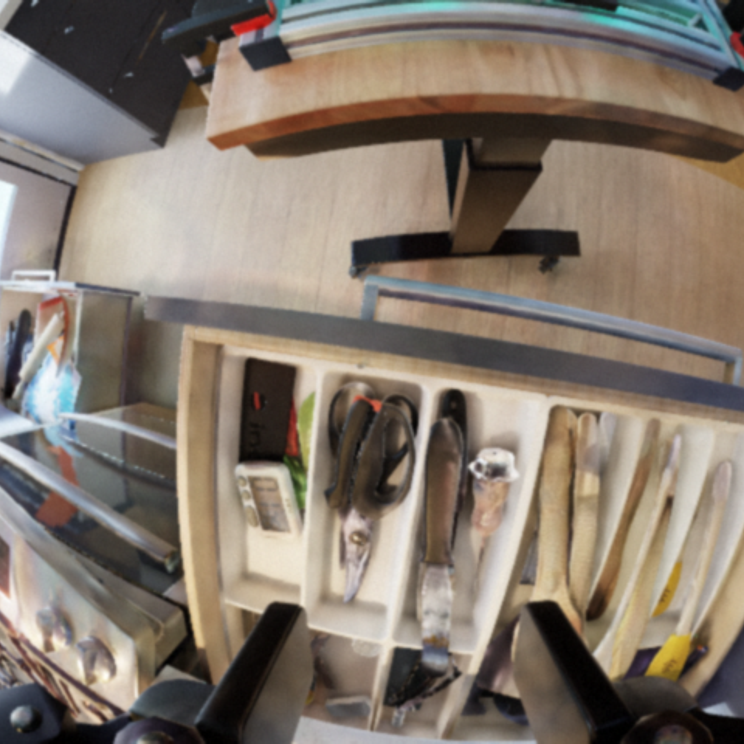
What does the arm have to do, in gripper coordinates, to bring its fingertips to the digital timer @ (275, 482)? The fingertips will meet the digital timer @ (275, 482) after a gripper-frame move of 12.6 cm to the left, 4.1 cm down and 27.1 cm forward.
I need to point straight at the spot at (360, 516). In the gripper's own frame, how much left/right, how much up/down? To line the gripper up with the spot at (360, 516) in its own frame, it should move 4.5 cm to the left and 7.1 cm down.
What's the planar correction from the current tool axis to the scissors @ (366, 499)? Move the gripper 3.8 cm to the left and 5.1 cm down.
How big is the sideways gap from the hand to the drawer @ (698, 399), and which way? Should be 20.9 cm to the right.
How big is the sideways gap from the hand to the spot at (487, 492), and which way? Should be 6.8 cm to the right.
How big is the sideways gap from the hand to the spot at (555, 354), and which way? Should be 9.2 cm to the right.
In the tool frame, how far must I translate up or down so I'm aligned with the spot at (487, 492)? For the arm to point straight at the spot at (487, 492), its up/down shift in the gripper frame is 4.0 cm down.
